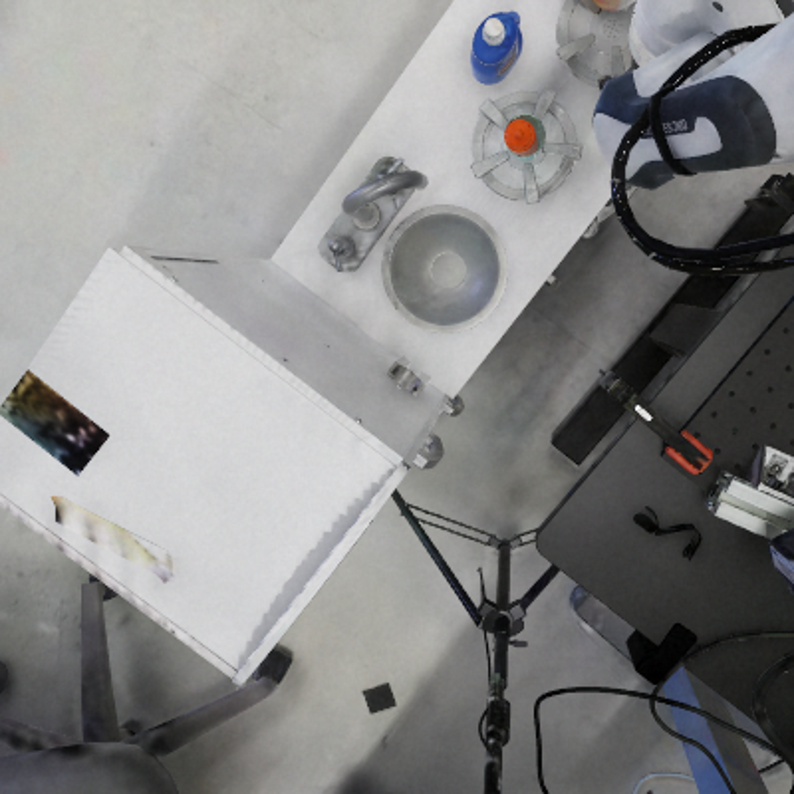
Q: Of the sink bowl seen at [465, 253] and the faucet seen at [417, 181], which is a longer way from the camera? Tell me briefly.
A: The sink bowl, it's more distant.
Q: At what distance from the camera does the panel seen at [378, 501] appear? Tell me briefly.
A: It's roughly 624 mm from the lens.
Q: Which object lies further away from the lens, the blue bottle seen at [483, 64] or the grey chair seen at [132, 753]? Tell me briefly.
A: The farther one is the grey chair.
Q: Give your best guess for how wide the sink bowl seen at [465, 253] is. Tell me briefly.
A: 164 mm or so.
